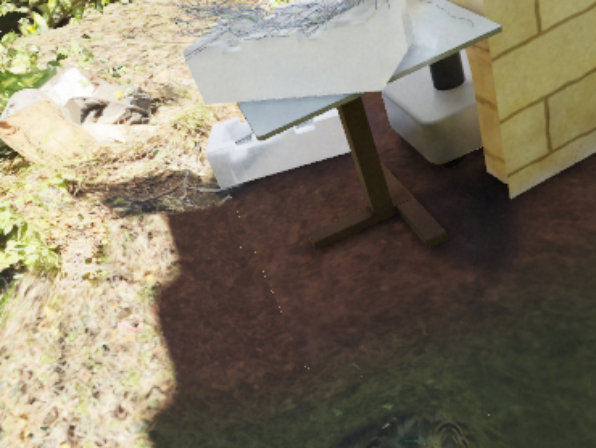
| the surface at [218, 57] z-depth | 2.12 m |
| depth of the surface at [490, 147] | 2.65 m |
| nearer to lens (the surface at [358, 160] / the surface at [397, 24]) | the surface at [397, 24] |
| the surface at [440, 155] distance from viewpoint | 2.79 m |
